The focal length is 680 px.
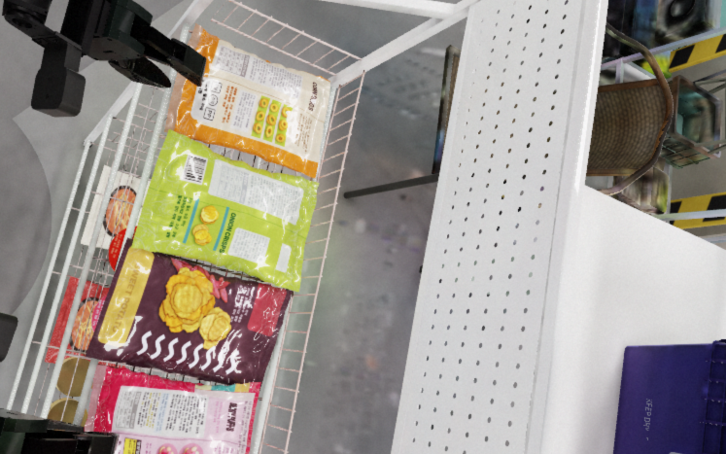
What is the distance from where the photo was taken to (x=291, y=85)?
99.9 centimetres

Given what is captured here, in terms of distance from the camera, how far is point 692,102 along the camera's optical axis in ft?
7.18

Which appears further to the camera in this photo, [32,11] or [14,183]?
[14,183]

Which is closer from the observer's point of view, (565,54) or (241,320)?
(565,54)

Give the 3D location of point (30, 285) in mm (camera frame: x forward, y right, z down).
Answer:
(1605, -795, 139)

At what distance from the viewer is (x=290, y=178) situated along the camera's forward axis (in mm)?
993

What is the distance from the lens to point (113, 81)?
175.6 centimetres

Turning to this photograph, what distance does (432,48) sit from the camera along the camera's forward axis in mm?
2331

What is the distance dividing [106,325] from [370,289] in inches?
50.85

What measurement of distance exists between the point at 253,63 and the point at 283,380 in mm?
1159

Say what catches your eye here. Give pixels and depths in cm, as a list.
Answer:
- pink snack bag (181,448): 86.0 cm
- white wire rack (551,246): 59.7 cm
- dark brown snack bag (180,332): 88.2 cm
- green snack bag (242,211): 92.3 cm
- wicker chair (627,136): 187.5 cm

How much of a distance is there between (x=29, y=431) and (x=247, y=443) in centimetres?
30.6

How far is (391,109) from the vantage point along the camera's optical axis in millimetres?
2214

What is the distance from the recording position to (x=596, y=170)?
181.9 centimetres

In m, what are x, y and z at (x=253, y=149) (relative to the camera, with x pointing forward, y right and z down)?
(0.970, -0.158, -0.111)

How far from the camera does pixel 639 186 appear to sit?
2036mm

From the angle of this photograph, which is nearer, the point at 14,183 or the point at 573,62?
the point at 573,62

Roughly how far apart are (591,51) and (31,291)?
143.4 cm
